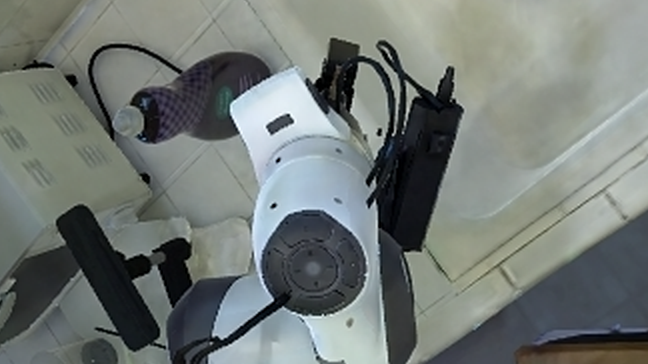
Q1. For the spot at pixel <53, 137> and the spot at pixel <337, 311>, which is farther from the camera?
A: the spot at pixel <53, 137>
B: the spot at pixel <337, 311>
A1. A

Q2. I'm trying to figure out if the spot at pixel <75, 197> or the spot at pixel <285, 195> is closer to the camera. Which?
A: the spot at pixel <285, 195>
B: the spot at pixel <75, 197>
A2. A

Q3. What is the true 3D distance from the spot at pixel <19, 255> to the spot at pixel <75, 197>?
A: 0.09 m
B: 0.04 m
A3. A

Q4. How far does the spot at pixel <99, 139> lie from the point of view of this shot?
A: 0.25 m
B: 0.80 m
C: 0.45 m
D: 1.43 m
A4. D

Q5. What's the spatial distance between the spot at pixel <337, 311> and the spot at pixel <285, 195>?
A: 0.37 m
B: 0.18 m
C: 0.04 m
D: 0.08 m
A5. D

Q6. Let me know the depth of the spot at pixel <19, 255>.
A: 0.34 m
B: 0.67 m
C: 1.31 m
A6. C

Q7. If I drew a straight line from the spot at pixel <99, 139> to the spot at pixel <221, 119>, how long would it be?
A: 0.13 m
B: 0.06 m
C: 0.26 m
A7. C

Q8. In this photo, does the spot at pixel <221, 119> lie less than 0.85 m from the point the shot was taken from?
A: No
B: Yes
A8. A

